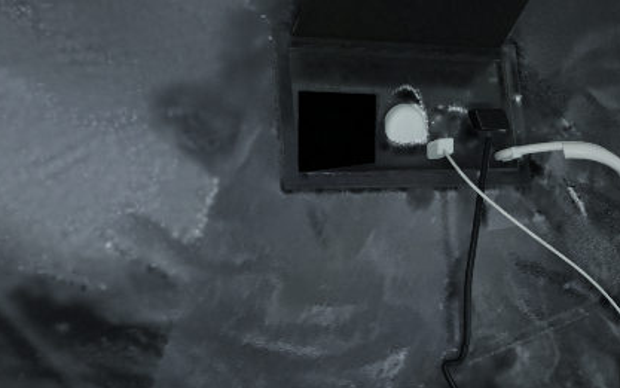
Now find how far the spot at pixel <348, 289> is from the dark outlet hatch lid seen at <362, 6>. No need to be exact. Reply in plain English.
Around 22 centimetres.
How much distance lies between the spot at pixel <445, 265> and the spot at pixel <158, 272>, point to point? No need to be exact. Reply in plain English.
23 centimetres or so.
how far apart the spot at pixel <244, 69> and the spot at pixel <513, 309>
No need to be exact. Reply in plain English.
Around 30 centimetres.
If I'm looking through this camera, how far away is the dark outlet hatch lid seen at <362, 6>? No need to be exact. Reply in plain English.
I'd say 60 centimetres.
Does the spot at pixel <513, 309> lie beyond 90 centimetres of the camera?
nope
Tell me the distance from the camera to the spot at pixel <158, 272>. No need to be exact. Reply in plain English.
Around 54 centimetres.
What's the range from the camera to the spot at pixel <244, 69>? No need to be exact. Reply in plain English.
It's 59 centimetres away.
